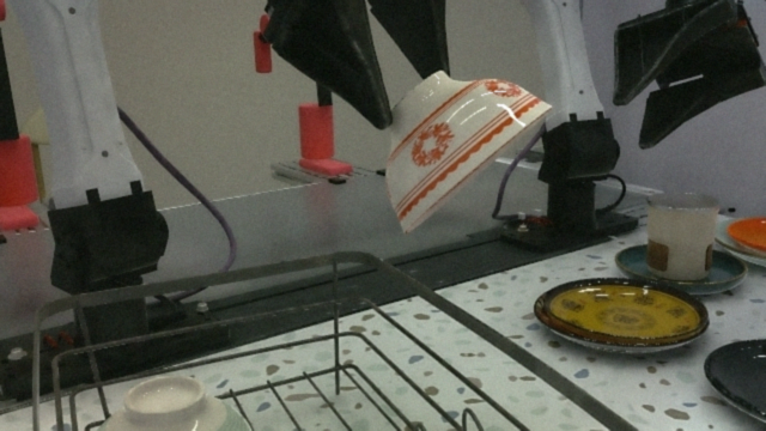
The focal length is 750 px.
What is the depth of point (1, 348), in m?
0.703
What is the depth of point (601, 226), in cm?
101.3
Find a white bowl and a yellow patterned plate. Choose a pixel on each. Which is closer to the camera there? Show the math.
White bowl: at (467, 123), depth: about 40.3 cm
Yellow patterned plate: at (596, 308), depth: about 75.3 cm
Depths: 40.3 < 75.3
Closer to the camera: white bowl
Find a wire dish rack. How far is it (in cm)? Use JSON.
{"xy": [469, 320], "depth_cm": 47.7}
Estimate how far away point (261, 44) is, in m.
1.618
